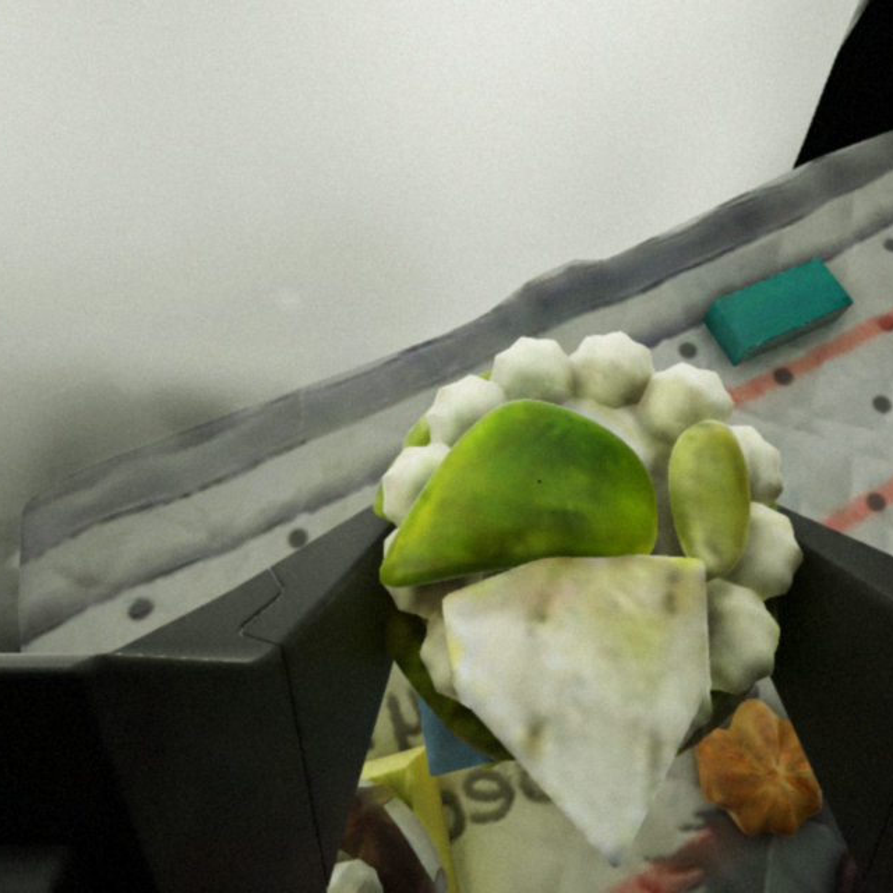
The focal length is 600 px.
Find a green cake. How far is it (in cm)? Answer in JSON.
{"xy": [585, 639], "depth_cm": 6.7}
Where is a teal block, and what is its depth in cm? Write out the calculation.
Position in the image: (738, 327)
Edge pixels: (714, 338), (838, 283)
Size in pixels = √((838 − 714)² + (338 − 283)²) = 136 px
Actual size ≈ 6.2 cm
Depth = focal length × actual size ÷ size in pixels = 600 × 6.2 ÷ 136 = 27.4 cm
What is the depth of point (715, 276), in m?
0.299
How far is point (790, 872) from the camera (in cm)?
21.0
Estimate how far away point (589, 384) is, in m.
0.086
